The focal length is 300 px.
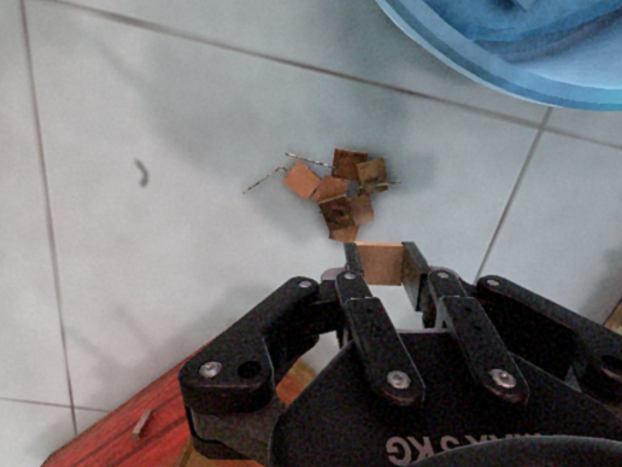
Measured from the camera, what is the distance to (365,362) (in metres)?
0.077

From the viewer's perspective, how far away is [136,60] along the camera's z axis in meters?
0.243

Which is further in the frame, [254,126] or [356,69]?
[254,126]

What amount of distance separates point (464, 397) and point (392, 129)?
0.220 m

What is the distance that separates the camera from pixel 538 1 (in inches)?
7.19

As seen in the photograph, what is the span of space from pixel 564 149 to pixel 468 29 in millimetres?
139

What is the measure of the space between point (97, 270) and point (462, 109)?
0.363 metres

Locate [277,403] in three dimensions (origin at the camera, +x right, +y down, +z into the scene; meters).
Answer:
(-0.008, 0.044, 0.080)

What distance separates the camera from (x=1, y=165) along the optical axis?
0.279 metres

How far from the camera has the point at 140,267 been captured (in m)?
0.308

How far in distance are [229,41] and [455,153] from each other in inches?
7.88

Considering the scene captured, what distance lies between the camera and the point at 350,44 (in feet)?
0.749

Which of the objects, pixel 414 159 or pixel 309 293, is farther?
pixel 414 159

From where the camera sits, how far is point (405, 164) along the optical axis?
25.7 cm

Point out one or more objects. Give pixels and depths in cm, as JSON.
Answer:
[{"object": "dark brown square block", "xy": [335, 221], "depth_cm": 26.2}]

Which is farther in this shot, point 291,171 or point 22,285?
point 22,285

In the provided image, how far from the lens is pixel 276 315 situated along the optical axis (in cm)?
10.0

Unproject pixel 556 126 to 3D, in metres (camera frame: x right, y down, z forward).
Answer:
(0.209, -0.091, 0.238)
